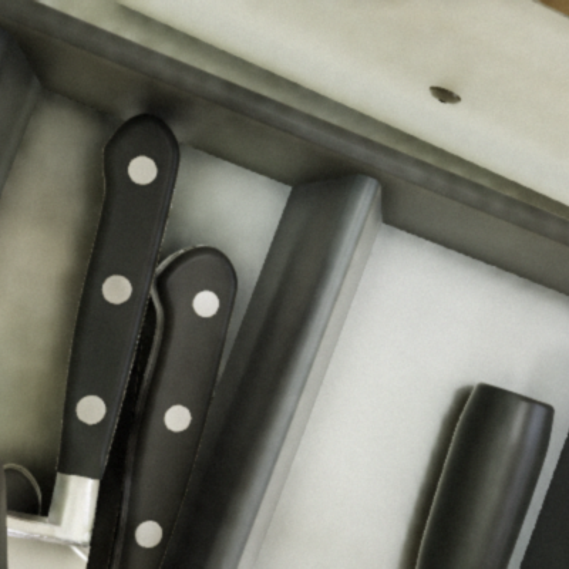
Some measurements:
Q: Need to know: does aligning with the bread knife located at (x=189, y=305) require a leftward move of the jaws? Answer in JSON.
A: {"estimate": true}
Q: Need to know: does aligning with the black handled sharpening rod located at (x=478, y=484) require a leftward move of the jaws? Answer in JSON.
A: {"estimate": false}
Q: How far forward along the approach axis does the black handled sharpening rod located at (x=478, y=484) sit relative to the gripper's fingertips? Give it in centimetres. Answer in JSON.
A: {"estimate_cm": 18.8}
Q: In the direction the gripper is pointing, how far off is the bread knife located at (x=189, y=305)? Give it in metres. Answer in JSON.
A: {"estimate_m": 0.184}
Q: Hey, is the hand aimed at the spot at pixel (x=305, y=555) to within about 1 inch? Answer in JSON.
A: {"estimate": false}
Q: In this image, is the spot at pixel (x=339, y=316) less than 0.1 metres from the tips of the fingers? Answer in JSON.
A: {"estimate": false}
